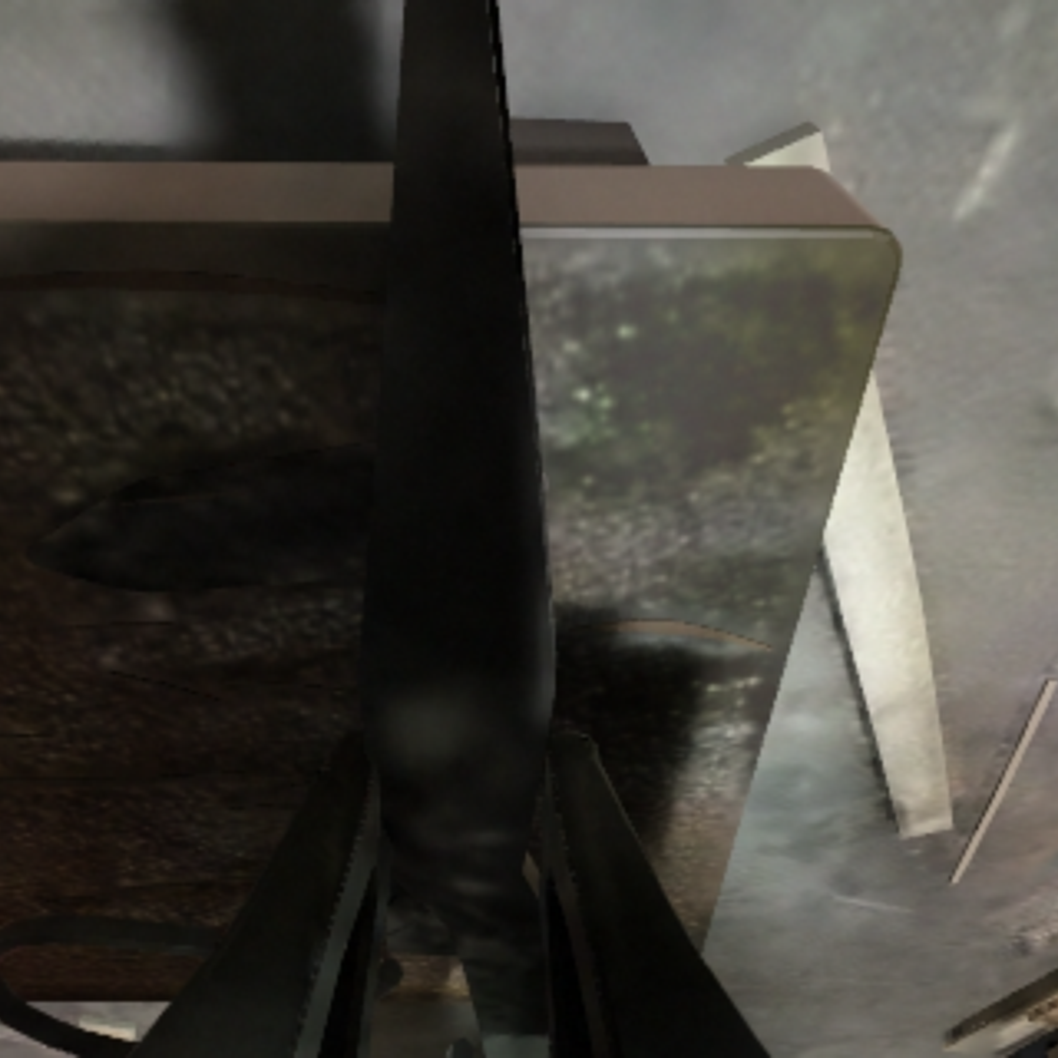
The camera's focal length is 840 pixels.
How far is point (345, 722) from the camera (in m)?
0.12
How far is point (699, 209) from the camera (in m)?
0.08
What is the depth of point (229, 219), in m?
0.08
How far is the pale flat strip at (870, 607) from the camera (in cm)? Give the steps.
True span ~ 2.2 cm
Edges: (839, 614), (920, 598)
Apparent span = sqrt((920 - 839)**2 + (614 - 598)**2) = 83 px
Distance = focal length * true span / apparent span = 840 * 2.2 / 83 = 22.3 cm
